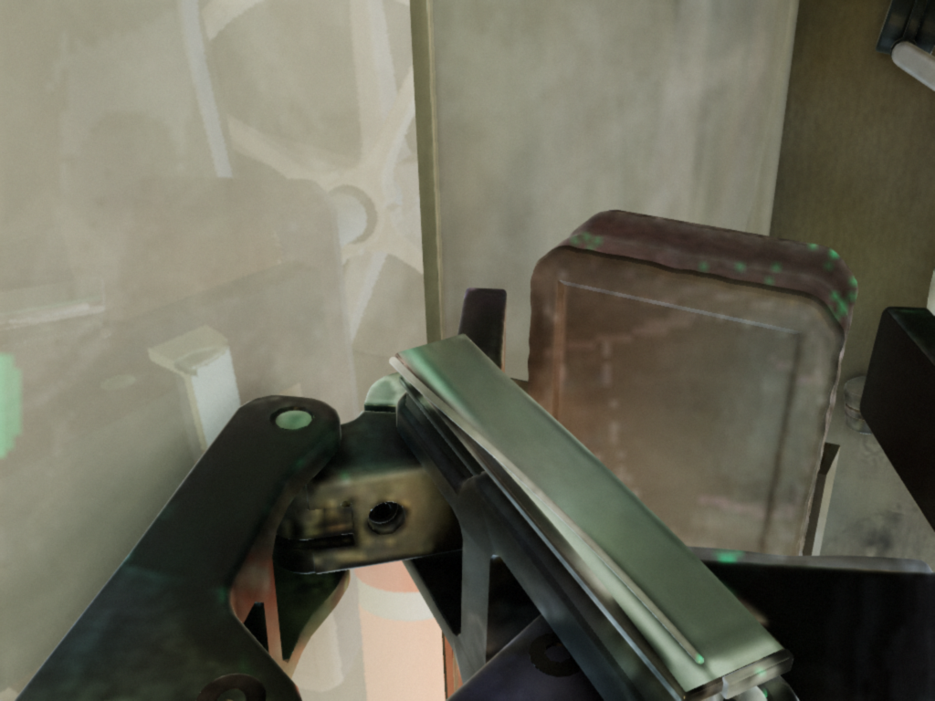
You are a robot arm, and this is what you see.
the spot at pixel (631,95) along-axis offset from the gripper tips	0.170 m
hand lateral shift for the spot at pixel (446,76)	0.046 m left
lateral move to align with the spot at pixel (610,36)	0.006 m left
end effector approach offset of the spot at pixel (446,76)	0.024 m
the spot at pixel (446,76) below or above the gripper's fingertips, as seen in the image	above
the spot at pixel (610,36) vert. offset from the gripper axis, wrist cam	0.031 m up
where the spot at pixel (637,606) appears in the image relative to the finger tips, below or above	below
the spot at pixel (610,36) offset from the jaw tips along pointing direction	0.140 m
